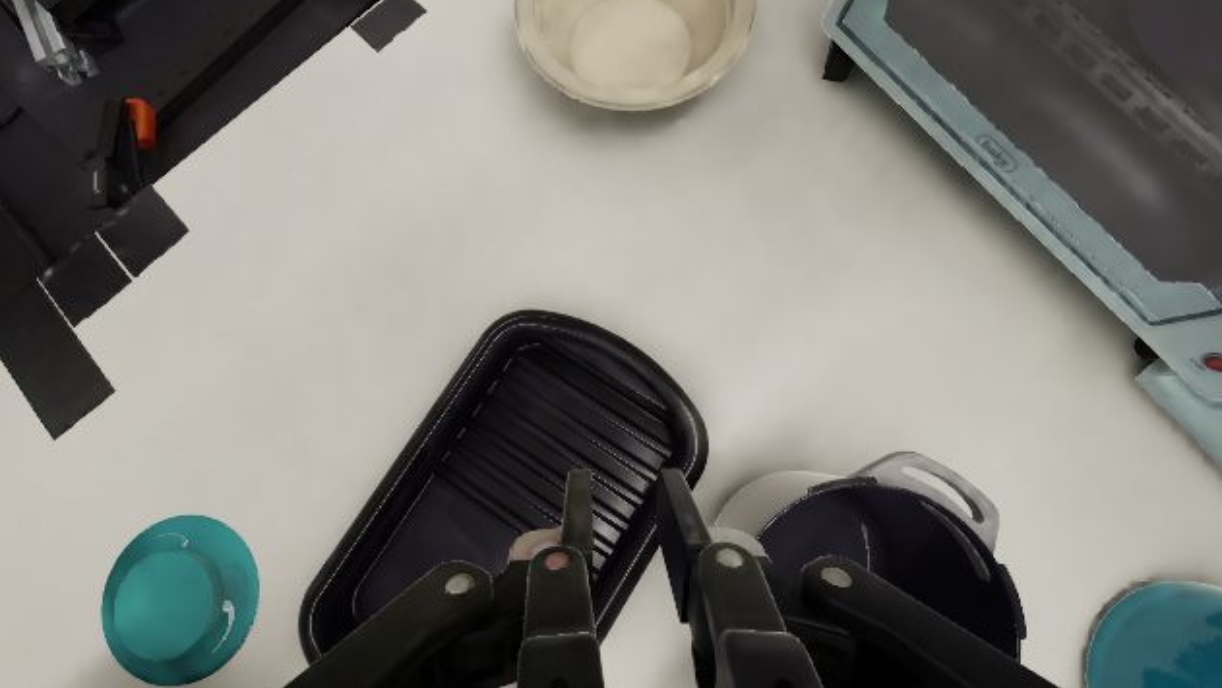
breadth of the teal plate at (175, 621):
10.2 centimeters
